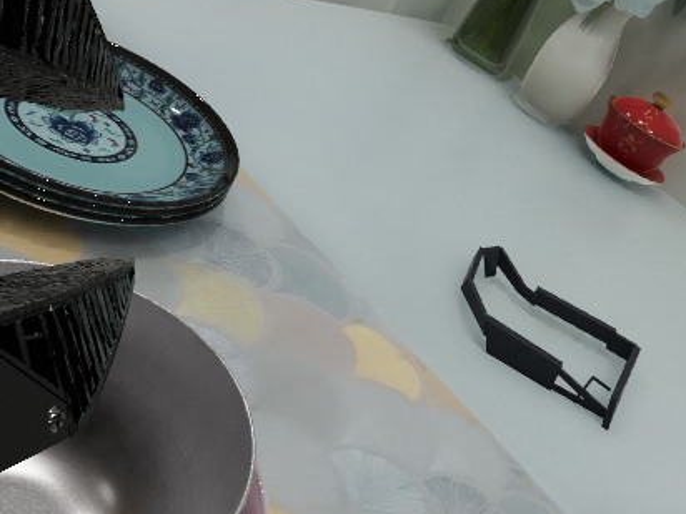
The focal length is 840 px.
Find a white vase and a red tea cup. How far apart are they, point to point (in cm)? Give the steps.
White vase: at (580, 55), depth ≈ 101.3 cm
Red tea cup: at (646, 148), depth ≈ 97.6 cm
Gap in the image plane ≈ 13.8 cm
Depth gap = 101.3 - 97.6 = 3.7 cm
Total distance = √(gap in the image plane² + depth gap²) = √(13.8² + 3.7²) = 14.3 cm
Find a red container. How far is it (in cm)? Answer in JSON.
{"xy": [656, 118], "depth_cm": 97.4}
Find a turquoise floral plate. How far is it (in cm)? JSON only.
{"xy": [29, 198], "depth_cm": 38.6}
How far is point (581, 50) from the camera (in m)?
1.011
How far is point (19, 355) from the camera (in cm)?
13.8
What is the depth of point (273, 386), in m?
0.403
